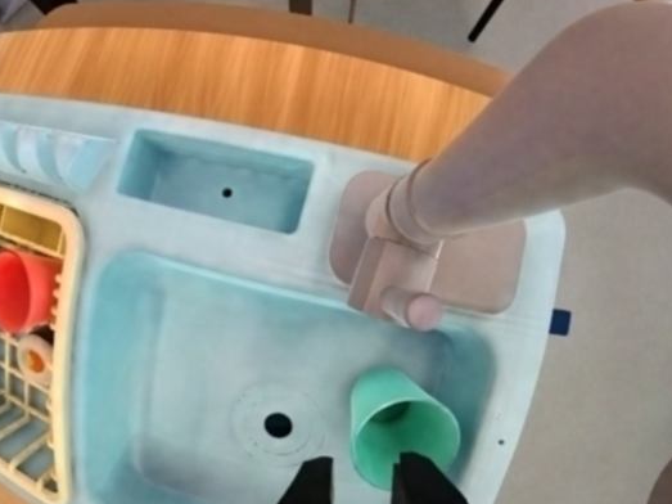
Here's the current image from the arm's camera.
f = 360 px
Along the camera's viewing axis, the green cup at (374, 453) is 170 millimetres out.
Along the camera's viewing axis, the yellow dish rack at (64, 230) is 146 millimetres out.
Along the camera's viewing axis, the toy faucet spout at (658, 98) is 17 millimetres out.
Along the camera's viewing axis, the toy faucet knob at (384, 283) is 109 millimetres out.
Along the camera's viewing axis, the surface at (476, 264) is 150 millimetres out.
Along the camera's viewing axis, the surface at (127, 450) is 194 millimetres out.
